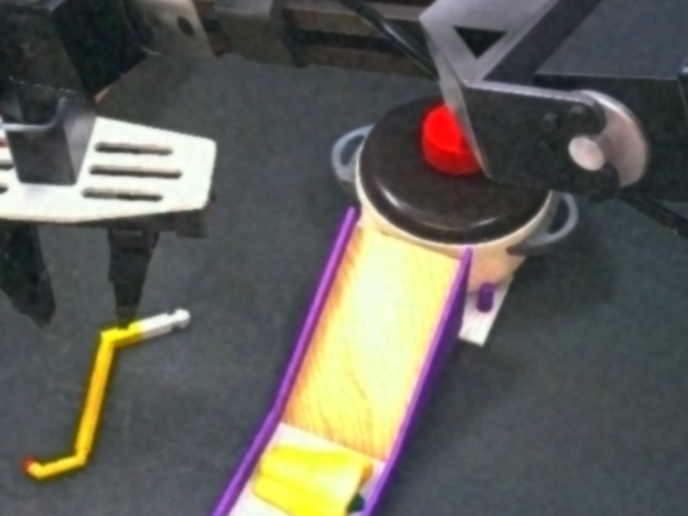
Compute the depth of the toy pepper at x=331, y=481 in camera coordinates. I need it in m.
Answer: 0.634
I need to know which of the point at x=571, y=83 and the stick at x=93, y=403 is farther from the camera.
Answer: stick at x=93, y=403
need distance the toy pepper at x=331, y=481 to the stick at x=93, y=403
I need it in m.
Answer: 0.145
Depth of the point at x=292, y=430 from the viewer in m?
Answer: 0.679
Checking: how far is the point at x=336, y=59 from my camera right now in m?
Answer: 0.359
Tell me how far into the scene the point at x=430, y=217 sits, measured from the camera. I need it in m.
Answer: 0.688
